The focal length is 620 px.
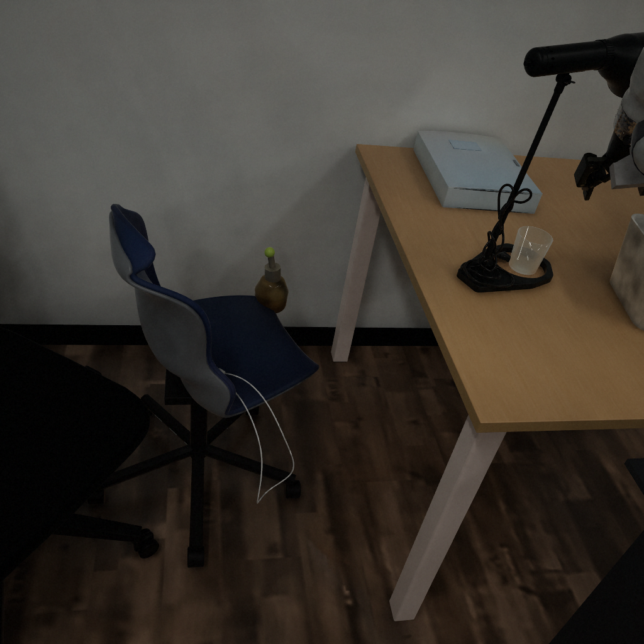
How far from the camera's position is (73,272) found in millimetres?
1887

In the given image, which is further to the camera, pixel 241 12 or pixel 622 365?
pixel 241 12

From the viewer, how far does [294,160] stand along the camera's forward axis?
175.8 centimetres

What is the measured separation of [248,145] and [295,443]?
0.874m

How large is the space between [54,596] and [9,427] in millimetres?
468

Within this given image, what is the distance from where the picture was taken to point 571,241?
4.834 feet

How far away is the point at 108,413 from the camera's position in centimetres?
128.5

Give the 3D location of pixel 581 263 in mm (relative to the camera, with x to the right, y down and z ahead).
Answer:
(585, -133, 1399)

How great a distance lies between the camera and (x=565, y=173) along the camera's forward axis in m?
1.786

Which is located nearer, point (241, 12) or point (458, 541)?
point (241, 12)

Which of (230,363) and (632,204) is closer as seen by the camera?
(230,363)

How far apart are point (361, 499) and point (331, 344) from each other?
0.642 meters

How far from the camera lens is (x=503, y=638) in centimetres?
149.4

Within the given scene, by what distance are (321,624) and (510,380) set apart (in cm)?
80.0

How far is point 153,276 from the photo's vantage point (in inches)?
56.17

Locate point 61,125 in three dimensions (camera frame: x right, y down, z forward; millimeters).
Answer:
(-671, -507, 1601)

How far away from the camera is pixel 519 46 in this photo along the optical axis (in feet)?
5.399

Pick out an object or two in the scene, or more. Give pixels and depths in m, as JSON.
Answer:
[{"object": "office chair", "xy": [258, 353], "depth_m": 1.478}, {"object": "cardboard box", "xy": [456, 175], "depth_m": 1.531}, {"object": "translucent cup", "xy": [522, 251], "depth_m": 1.290}, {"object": "black desk lamp", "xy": [617, 65], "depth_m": 1.026}]
